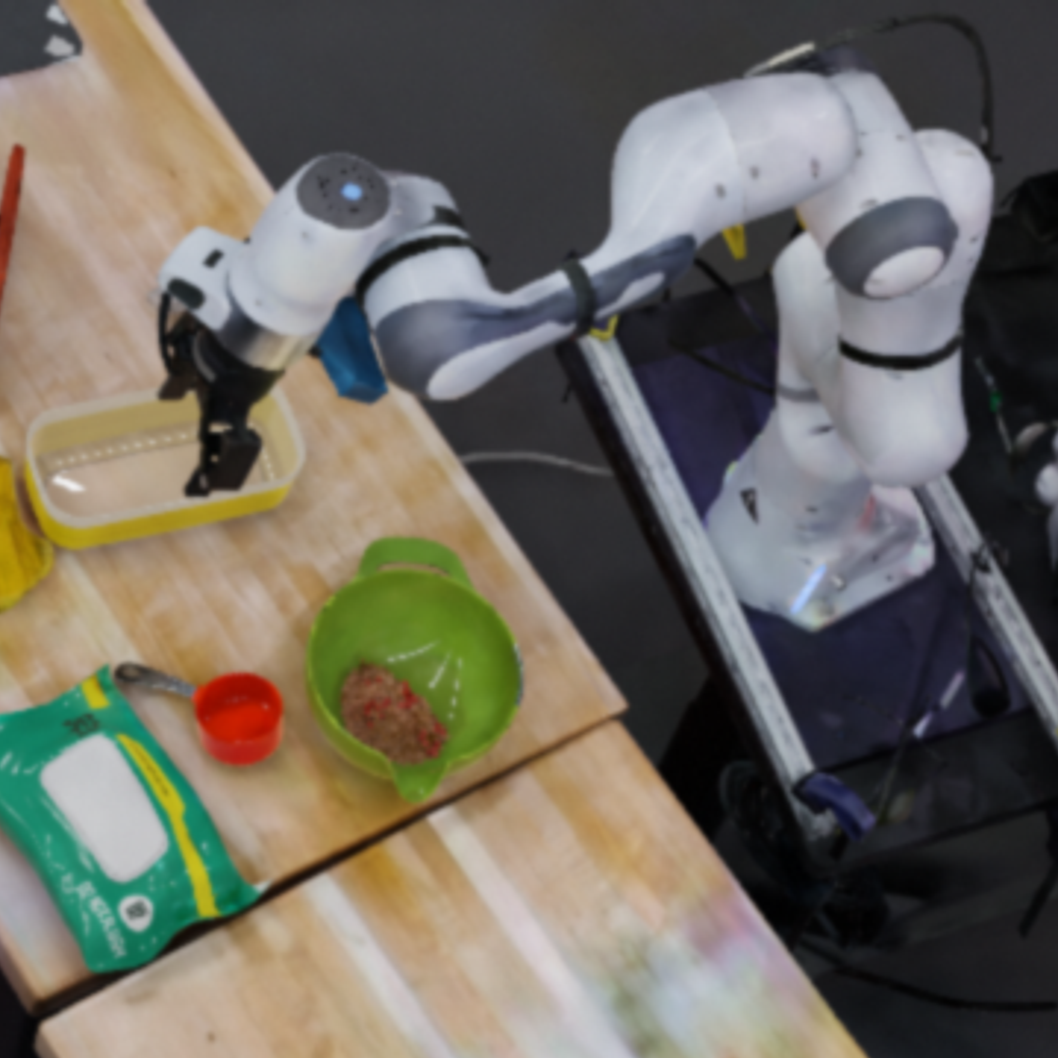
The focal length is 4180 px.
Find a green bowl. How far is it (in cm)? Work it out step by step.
Location: (421, 650)
Edges: (335, 591), (493, 749)
Span in pixels = √((493 - 335)² + (749 - 591)²) = 223 px
Real span ≈ 19.2 cm
Depth = focal length × real span / span in pixels = 4180 × 19.2 / 223 = 359.9 cm
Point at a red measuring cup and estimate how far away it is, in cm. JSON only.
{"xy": [227, 727], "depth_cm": 353.6}
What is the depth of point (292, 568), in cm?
363.6
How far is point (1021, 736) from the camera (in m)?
3.910
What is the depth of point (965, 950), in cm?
468.5
